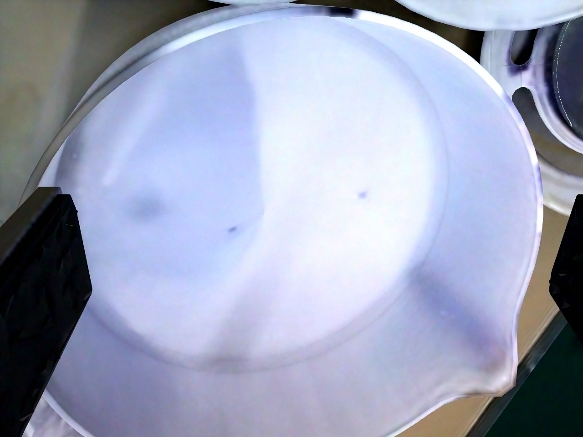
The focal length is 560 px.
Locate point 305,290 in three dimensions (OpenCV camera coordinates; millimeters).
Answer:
(7, 34, 261)

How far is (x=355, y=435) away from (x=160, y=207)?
4.96 inches

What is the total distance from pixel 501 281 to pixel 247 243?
105mm

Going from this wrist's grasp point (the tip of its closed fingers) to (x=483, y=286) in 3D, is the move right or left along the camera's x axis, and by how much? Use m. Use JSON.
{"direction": "right", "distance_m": 0.073}

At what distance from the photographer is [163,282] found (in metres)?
0.240

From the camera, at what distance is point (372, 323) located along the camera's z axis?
0.897 feet

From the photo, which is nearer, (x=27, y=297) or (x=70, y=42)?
(x=27, y=297)

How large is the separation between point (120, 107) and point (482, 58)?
0.452ft

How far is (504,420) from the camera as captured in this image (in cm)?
37.7

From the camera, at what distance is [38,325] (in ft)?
0.282

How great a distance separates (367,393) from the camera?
250mm

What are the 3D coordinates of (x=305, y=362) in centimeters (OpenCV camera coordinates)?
(0.7, 7.0, 27.2)

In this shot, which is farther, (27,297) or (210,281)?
(210,281)

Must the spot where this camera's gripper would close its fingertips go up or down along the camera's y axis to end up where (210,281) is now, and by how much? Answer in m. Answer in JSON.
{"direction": "down", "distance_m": 0.023}

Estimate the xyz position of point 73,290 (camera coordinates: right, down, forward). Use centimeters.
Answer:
(-3.9, 1.3, 10.0)

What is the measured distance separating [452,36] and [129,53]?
129mm

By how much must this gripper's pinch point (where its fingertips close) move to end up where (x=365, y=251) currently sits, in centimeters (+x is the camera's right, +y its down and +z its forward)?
(2.9, 1.1, 15.5)

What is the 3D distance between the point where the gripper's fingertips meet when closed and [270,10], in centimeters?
7.0

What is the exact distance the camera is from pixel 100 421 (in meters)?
0.199

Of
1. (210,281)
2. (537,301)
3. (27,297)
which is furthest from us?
(537,301)

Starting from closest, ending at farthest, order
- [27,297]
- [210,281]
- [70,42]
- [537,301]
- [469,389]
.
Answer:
[27,297]
[70,42]
[469,389]
[210,281]
[537,301]

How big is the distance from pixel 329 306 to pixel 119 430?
0.110 meters

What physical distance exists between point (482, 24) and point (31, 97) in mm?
155

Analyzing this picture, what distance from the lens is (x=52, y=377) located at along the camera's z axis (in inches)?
7.26

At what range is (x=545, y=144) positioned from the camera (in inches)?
10.42

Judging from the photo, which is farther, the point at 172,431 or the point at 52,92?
the point at 172,431

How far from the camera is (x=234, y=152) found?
221 mm
